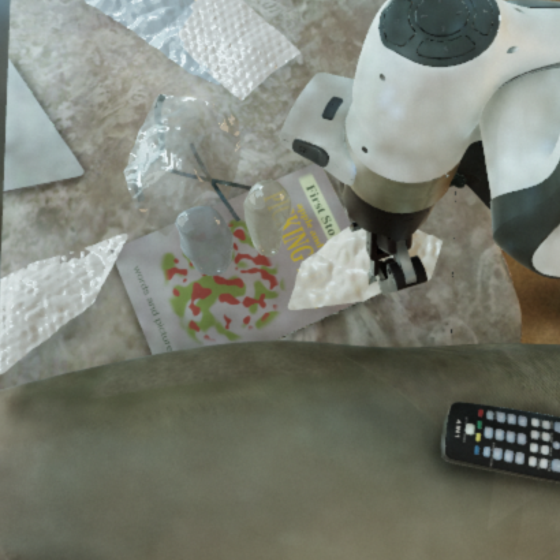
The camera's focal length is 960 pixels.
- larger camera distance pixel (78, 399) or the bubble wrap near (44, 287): the bubble wrap near (44, 287)
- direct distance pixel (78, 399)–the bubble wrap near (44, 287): 182 millimetres
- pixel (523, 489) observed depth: 732 millimetres
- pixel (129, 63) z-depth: 1032 millimetres
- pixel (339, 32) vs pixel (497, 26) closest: pixel (497, 26)
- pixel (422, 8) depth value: 559 millimetres
